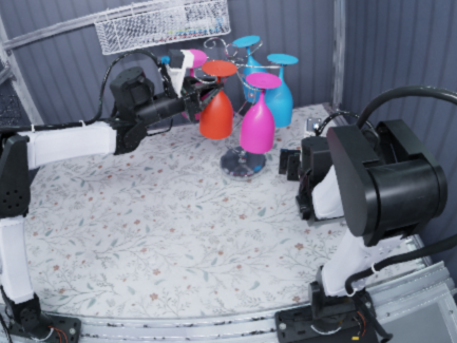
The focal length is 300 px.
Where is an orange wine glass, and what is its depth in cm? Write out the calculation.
Location: (217, 121)
Edge pixels: (199, 115), (233, 115)
Size in the image = 233 − 199 = 34 px
True size ≈ 7.7 cm
Depth = focal length × true size ÷ size in the image = 300 × 7.7 ÷ 34 = 67.9 cm
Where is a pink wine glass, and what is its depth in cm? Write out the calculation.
Location: (258, 135)
Edge pixels: (242, 119), (275, 123)
Size in the image = √((275 − 242)² + (123 − 119)²) = 33 px
True size ≈ 7.3 cm
Depth = focal length × true size ÷ size in the image = 300 × 7.3 ÷ 33 = 66.4 cm
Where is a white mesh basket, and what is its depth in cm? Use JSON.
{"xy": [162, 42], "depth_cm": 82.7}
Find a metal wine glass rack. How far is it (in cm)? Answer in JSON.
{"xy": [252, 166], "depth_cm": 82.4}
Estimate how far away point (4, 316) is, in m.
0.537
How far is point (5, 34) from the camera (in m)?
0.907
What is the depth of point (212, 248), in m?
0.652
